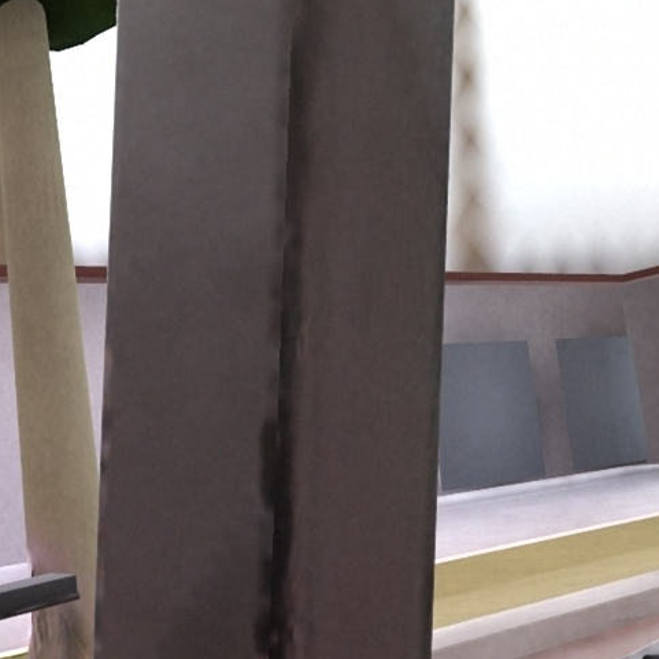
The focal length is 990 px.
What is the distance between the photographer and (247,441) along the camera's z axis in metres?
0.100

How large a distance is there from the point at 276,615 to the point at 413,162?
5.1 centimetres

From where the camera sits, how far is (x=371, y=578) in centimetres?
11.0

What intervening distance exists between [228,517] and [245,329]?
1.9 cm

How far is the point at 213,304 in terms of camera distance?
10.3cm

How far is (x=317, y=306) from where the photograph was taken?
0.101 meters

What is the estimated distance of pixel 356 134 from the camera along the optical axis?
0.105m

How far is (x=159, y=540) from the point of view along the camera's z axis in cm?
10.8

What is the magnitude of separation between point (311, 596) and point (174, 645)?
17 mm

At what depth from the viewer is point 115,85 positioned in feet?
0.376

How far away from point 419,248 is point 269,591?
0.042m

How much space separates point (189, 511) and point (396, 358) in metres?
0.028

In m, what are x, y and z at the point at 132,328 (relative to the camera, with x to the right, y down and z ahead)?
(-0.022, 0.000, 0.112)

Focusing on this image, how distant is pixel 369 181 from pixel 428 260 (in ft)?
0.046

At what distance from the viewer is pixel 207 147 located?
0.342 feet

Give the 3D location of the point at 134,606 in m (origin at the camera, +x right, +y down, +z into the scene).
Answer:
(-0.022, 0.031, 0.111)

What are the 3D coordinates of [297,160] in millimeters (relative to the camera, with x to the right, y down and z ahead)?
(-3, -17, 98)

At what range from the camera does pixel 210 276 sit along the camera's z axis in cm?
10.4
